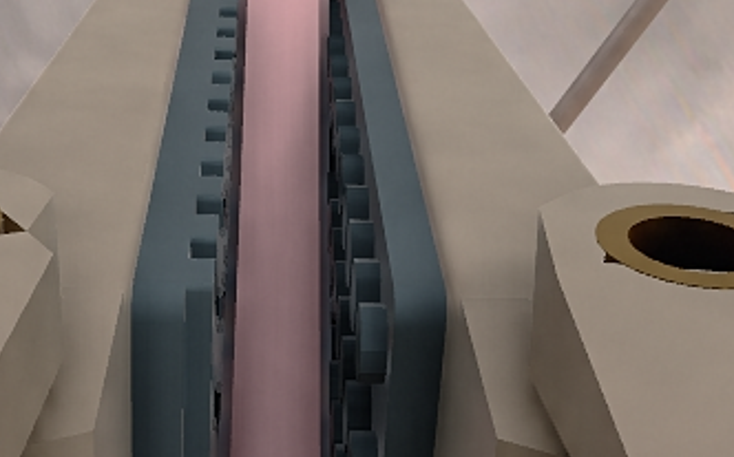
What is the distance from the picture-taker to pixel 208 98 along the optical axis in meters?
0.07

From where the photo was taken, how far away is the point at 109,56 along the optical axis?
0.07m

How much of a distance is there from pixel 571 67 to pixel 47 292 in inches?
33.63

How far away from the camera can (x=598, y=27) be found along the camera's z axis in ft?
2.81

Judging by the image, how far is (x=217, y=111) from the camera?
72mm

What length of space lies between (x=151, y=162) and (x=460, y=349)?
19mm

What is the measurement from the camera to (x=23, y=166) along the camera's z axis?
60mm

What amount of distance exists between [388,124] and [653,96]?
33.31 inches

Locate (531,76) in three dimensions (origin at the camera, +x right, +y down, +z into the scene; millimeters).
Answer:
(102, -95, 882)

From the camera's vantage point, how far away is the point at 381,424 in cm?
5.7

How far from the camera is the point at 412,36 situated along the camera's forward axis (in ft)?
0.26

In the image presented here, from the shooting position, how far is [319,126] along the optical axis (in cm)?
8.4

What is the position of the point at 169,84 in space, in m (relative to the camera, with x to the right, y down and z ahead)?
(-0.010, -0.007, 0.071)

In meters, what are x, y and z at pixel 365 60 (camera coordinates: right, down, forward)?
(0.000, -0.009, 0.079)

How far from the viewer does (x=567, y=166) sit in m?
0.06

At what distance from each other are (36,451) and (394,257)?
0.02m
